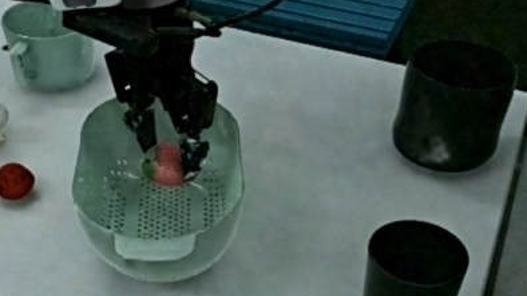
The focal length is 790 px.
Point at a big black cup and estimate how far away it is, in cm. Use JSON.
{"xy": [434, 135], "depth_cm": 94.9}
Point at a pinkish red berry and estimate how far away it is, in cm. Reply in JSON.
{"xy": [161, 166], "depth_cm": 86.8}
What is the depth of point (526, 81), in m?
2.29
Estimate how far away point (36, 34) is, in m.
1.16
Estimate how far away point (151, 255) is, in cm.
71.6
